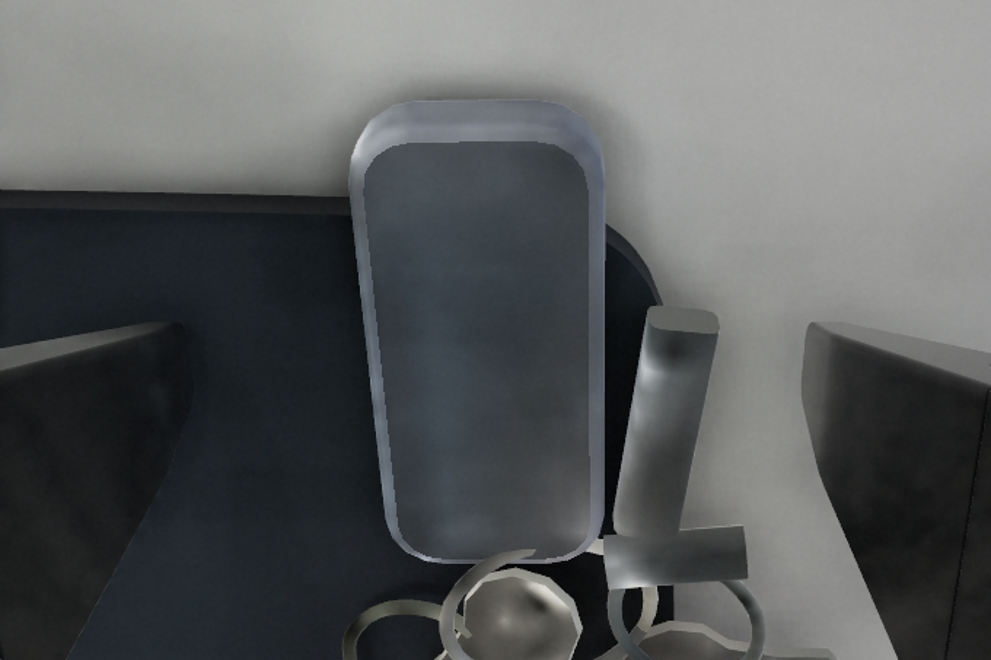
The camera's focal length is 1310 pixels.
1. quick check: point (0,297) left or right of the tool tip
To grasp point (0,297), the jaws have to slide left.
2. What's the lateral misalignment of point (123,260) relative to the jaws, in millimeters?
The sideways correction needed to align the end effector with point (123,260) is 48 millimeters left.
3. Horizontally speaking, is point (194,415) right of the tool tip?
No.
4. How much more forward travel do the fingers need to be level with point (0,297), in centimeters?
Measured along the approach axis, the fingertips are short of point (0,297) by 1.1 centimeters.
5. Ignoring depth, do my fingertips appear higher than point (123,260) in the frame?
No.
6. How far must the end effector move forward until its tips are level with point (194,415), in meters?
Along where the gripper points, the separation between its tips and point (194,415) is 0.014 meters.
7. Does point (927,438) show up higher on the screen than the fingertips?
No.
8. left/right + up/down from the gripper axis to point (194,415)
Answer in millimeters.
The alignment correction needed for point (194,415) in the gripper frame is 43 millimeters left and 17 millimeters down.
